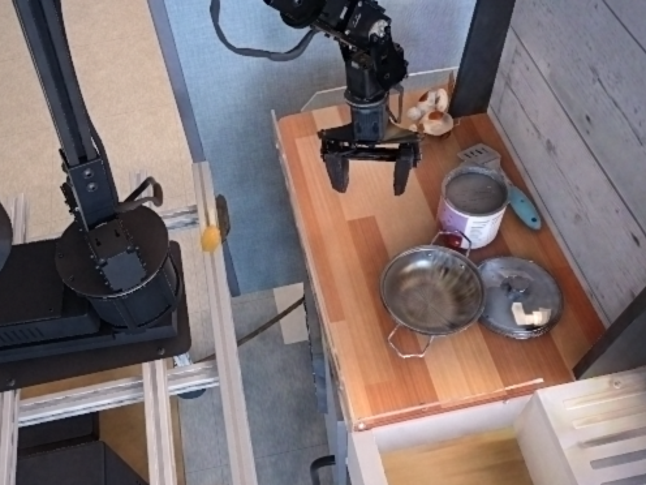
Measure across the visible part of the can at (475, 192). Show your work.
Real size ~ 6.9 cm
Edges: (460, 230), (485, 167)
Apparent size = sqrt((485 - 460)**2 + (230 - 167)**2) = 68 px
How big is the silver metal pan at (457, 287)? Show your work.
Real size ~ 9.5 cm
Edges: (390, 315), (478, 269)
Apparent size = sqrt((478 - 390)**2 + (315 - 269)**2) = 99 px
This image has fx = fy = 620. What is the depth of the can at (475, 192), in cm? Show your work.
Distance from the camera = focal length * real size / apparent size = 620 * 6.9 / 68 = 62.9 cm
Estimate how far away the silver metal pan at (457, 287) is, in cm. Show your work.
Distance from the camera = focal length * real size / apparent size = 620 * 9.5 / 99 = 59.5 cm
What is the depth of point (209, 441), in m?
1.07
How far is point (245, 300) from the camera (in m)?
1.22
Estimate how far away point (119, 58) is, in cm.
167.8
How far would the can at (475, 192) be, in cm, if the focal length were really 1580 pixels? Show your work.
Distance from the camera = focal length * real size / apparent size = 1580 * 6.9 / 68 = 160.3 cm
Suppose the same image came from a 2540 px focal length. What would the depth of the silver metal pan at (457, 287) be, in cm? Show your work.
Distance from the camera = focal length * real size / apparent size = 2540 * 9.5 / 99 = 243.7 cm
